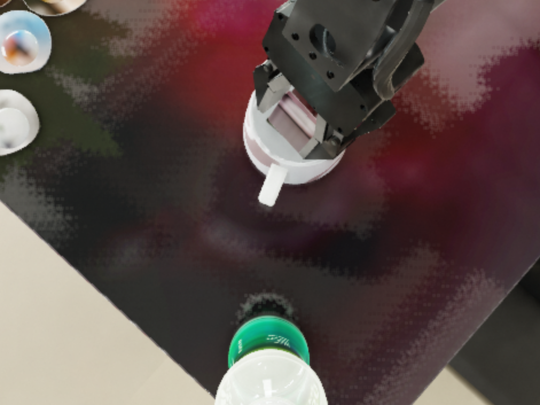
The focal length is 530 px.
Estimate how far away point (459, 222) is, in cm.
50.6
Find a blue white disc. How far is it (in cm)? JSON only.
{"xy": [16, 45], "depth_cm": 49.4}
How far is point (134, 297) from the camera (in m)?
0.49
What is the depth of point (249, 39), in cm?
50.6
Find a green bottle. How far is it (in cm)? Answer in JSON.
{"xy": [273, 372], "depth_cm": 32.2}
